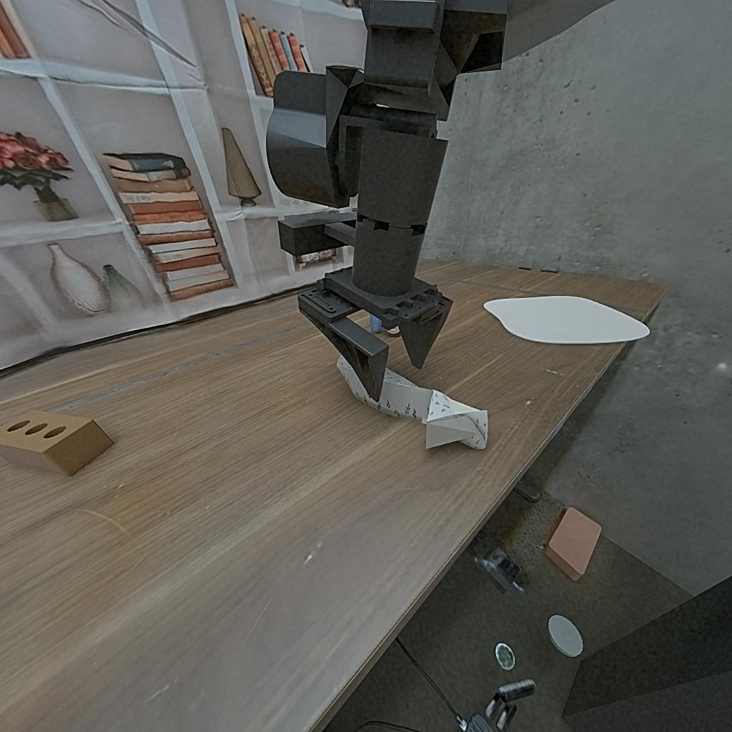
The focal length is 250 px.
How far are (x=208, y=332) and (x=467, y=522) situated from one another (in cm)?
60.0

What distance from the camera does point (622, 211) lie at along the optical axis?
1.955ft

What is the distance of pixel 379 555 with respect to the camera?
0.592ft

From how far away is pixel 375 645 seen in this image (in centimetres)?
14.4

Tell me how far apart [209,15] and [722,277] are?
1.12 meters

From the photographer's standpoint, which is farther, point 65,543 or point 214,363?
point 214,363

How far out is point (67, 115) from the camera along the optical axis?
0.40 metres

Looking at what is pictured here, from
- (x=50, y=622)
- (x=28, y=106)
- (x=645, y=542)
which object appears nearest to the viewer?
(x=50, y=622)

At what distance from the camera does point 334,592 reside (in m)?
0.17

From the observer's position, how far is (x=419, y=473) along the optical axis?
0.761 ft

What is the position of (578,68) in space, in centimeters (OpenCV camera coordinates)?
(48.0, -67.2, 56.9)

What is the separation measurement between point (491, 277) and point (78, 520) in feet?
3.00

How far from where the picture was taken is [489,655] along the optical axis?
700 millimetres

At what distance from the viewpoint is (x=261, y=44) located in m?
0.52

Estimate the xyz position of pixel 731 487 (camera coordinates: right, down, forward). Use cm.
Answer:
(90.1, 30.0, 62.1)

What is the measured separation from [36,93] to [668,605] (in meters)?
1.83

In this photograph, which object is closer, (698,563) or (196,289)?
(196,289)
